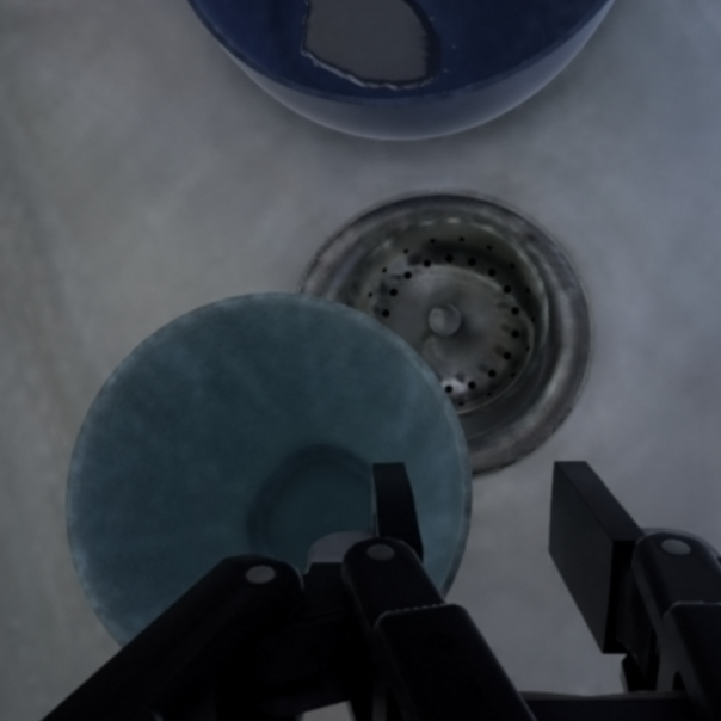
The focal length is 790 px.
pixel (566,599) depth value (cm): 27.9
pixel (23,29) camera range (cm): 35.3
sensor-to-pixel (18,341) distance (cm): 31.2
